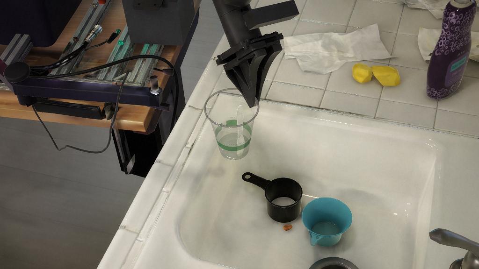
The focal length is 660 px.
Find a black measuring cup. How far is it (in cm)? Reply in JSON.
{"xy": [279, 211], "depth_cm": 133.7}
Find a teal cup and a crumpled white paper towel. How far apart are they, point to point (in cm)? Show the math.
Teal cup: at (326, 231), depth ≈ 134.2 cm
Crumpled white paper towel: at (327, 55), depth ≈ 141.8 cm
Gap across the image ≈ 36.5 cm
Depth gap = 141.8 - 134.2 = 7.6 cm
Total distance = √(gap across the image² + depth gap²) = √(36.5² + 7.6²) = 37.3 cm
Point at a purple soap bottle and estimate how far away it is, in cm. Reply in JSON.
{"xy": [451, 38], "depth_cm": 120.6}
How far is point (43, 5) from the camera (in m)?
1.708
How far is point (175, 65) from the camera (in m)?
1.796
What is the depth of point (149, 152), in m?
2.035
